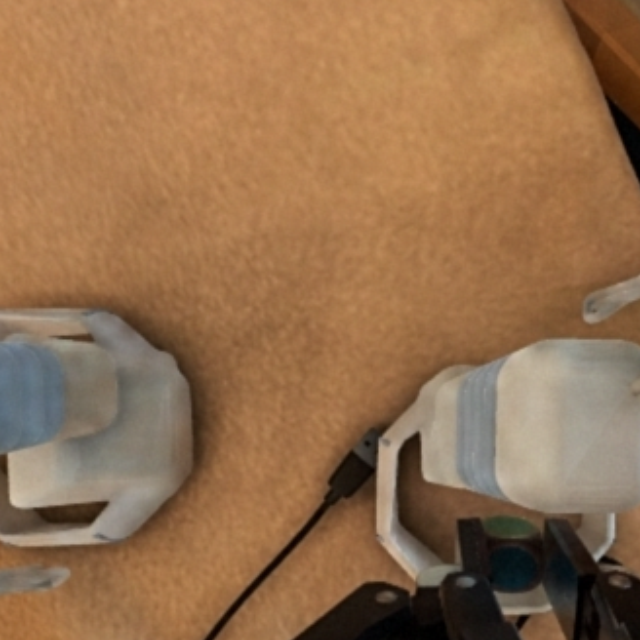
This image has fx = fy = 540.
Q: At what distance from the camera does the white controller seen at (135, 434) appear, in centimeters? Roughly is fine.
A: 20 cm
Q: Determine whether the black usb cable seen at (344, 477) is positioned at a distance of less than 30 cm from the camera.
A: yes
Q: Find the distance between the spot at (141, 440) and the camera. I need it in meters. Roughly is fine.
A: 0.20 m
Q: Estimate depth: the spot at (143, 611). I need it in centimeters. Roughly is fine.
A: 22 cm
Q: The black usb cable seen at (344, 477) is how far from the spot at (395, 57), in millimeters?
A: 170 mm
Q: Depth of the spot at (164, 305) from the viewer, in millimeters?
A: 244 mm
